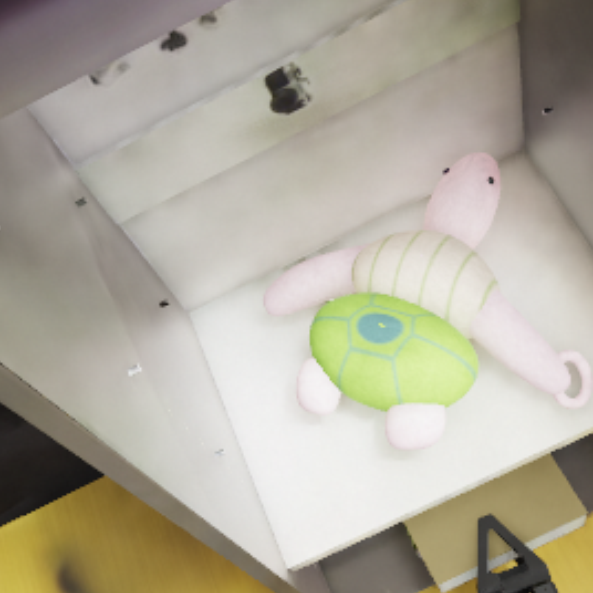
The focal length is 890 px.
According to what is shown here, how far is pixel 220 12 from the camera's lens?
66.0cm

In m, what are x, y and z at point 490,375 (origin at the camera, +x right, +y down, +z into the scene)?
(0.174, 0.072, 0.789)

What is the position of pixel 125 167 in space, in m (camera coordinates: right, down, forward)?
(-0.135, -0.098, 0.726)

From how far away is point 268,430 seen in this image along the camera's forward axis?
0.820m

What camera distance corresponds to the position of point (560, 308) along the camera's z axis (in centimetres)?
80.3

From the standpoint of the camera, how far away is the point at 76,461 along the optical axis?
1.264 meters

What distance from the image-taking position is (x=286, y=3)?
67.4 cm

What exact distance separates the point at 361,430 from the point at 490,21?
354 mm

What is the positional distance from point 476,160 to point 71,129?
35.1cm

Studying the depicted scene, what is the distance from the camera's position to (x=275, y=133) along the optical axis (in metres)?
0.758

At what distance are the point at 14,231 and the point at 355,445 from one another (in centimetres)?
40.6

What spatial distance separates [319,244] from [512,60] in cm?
24.3

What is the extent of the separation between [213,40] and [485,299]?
0.291m

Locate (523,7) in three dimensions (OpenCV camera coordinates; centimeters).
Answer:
(18.0, -22.3, 74.3)

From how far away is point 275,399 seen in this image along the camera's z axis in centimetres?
83.5

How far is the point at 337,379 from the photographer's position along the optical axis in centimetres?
73.9

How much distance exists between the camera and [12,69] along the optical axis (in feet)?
0.943
